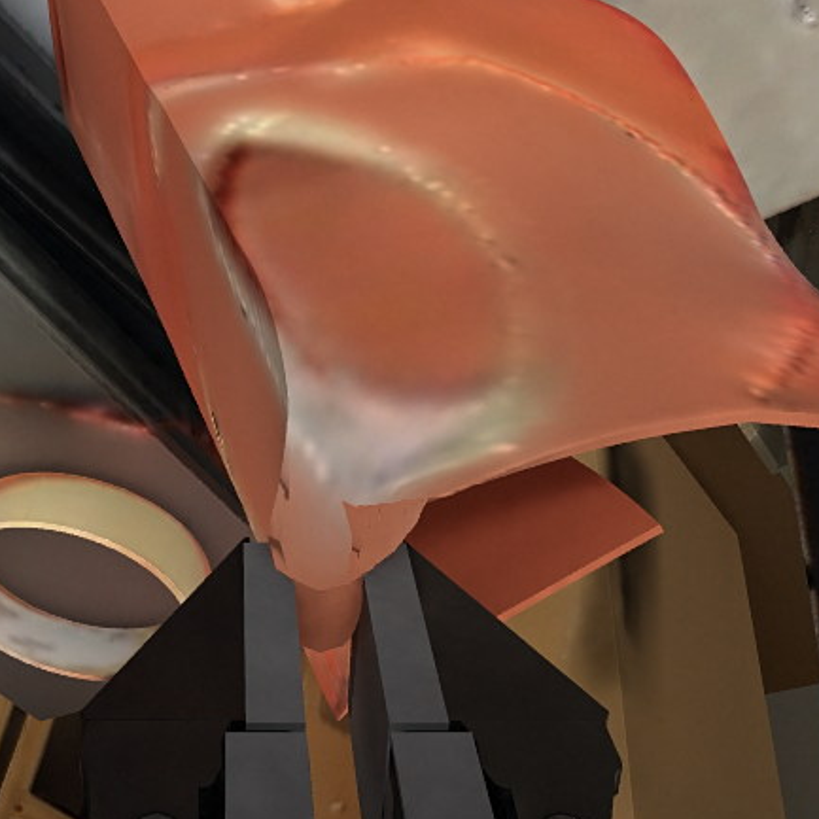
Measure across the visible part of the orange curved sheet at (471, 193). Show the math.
Physical span ≈ 12.0 cm
Opposite edges: (172, 344), (693, 83)
Span in the image = √((693 − 172)² + (344 − 83)²) = 583 px
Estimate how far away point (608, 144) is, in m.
0.222
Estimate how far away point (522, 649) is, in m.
0.133
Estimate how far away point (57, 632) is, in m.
0.500
